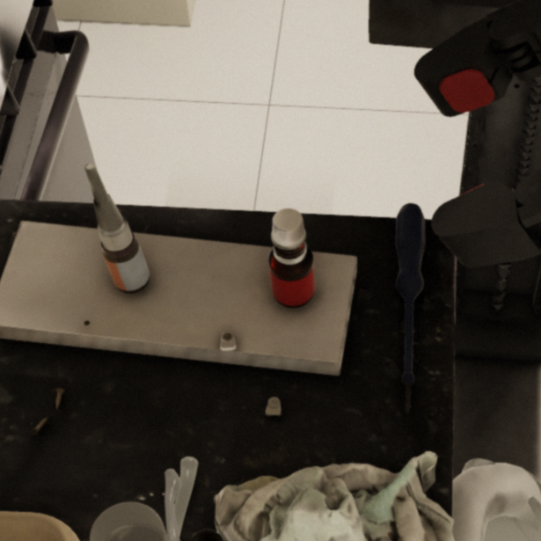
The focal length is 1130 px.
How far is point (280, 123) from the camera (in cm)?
237.7
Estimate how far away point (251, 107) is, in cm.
240.0
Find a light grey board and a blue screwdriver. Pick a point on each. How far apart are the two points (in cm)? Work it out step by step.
Light grey board: at (39, 275), depth: about 84.4 cm
Blue screwdriver: at (410, 230), depth: about 86.4 cm
Gap across the image: about 28.2 cm
Depth gap = 86.4 - 84.4 = 2.0 cm
Total distance = sqrt(gap across the image^2 + depth gap^2) = sqrt(28.2^2 + 2.0^2) = 28.3 cm
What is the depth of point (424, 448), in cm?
78.9
